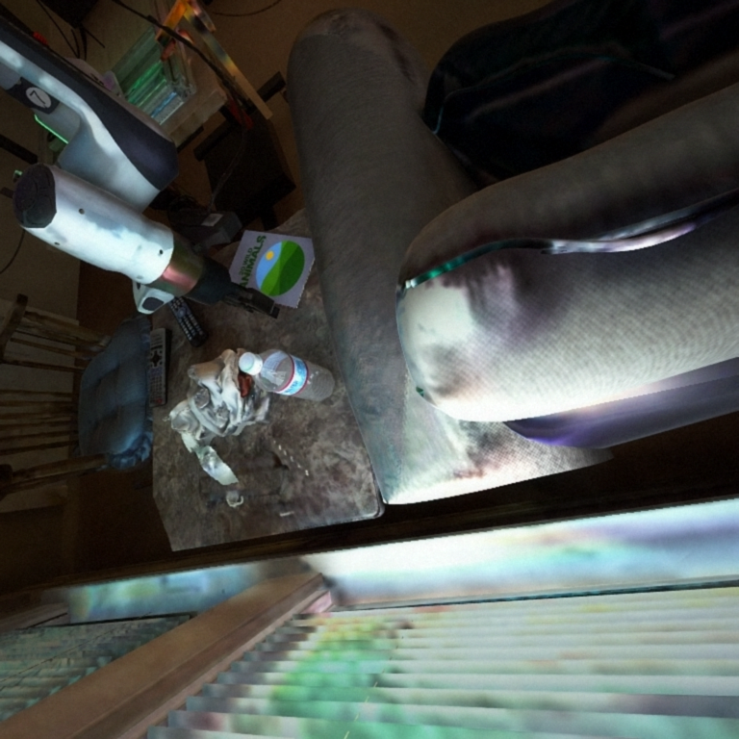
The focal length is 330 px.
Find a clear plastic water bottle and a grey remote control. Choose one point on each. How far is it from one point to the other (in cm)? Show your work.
Clear plastic water bottle: pixel (305, 385), depth ≈ 51.6 cm
Grey remote control: pixel (162, 343), depth ≈ 78.6 cm
Gap across the image ≈ 40.5 cm
Depth gap = 78.6 - 51.6 = 27.0 cm
Distance = √(gap across the image² + depth gap²) = √(40.5² + 27.0²) = 48.7 cm
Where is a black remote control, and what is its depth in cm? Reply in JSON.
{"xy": [191, 319], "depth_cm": 75.1}
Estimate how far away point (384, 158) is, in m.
0.481
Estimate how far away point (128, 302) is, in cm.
193.7
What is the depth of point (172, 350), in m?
0.802
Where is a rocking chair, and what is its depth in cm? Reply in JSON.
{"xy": [18, 314], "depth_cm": 92.4}
